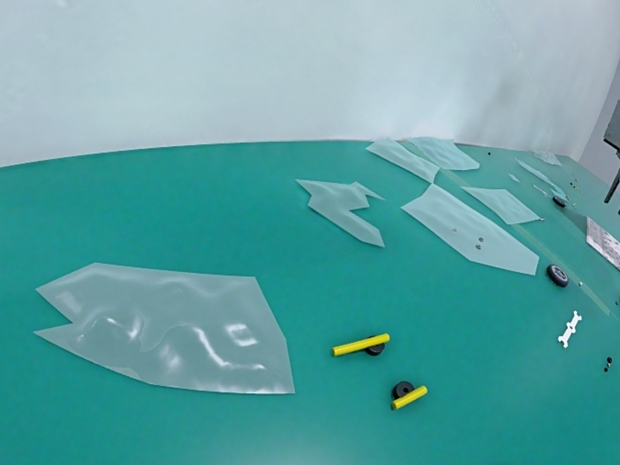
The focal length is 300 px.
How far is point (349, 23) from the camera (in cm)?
32.7
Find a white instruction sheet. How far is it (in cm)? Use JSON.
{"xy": [595, 232], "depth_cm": 45.1}
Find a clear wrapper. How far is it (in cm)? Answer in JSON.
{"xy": [342, 196], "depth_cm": 28.8}
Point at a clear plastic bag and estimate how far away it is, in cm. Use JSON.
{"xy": [218, 334], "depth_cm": 13.6}
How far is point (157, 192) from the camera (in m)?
0.234
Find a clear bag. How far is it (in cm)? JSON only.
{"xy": [403, 158], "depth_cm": 42.4}
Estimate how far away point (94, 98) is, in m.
0.228
